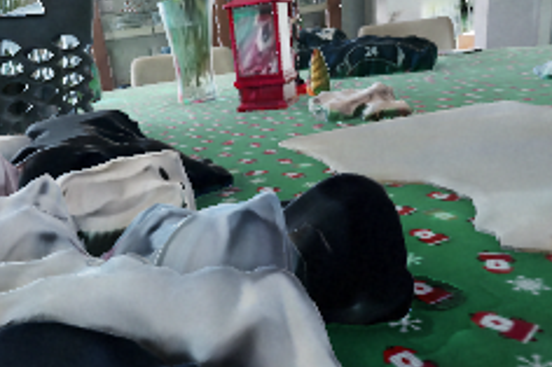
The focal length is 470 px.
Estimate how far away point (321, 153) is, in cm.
42.3
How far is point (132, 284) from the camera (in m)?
0.148
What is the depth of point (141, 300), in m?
0.145
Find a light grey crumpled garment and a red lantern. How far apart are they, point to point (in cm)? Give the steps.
Light grey crumpled garment: at (214, 230), depth ≈ 14.4 cm
Red lantern: at (253, 64), depth ≈ 73.2 cm
Difference in the image plane ≈ 24.2 cm
Depth difference = 73.2 - 14.4 = 58.8 cm
Distance = √(difference in the image plane² + depth difference²) = √(24.2² + 58.8²) = 63.6 cm
